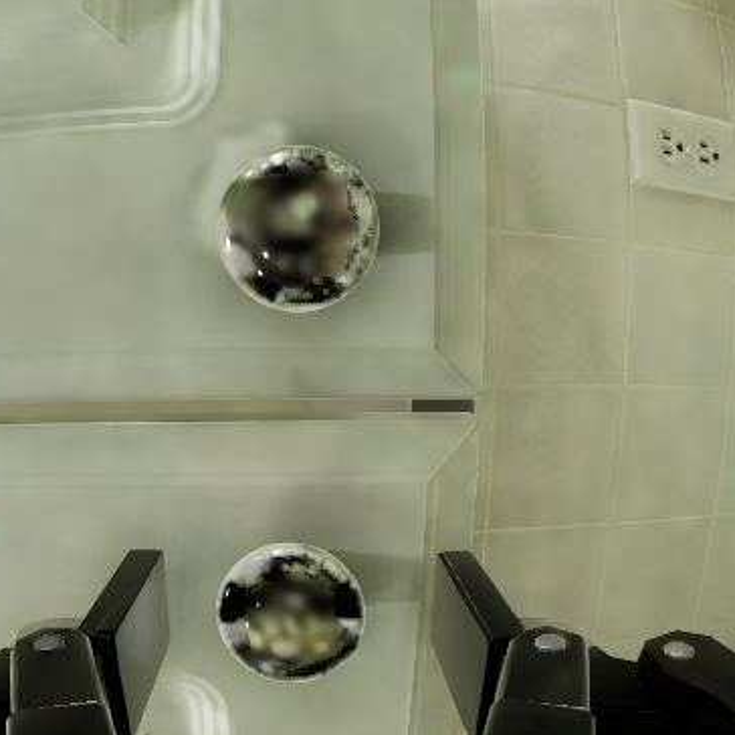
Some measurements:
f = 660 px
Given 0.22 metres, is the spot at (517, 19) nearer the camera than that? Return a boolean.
False

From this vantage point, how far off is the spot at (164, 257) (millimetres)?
129 millimetres.

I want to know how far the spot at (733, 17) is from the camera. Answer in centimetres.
48.0 centimetres.

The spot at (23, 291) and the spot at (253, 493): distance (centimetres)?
6.6 centimetres.

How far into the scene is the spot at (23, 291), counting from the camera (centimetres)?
12.4 centimetres.

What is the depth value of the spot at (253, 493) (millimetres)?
136 millimetres.

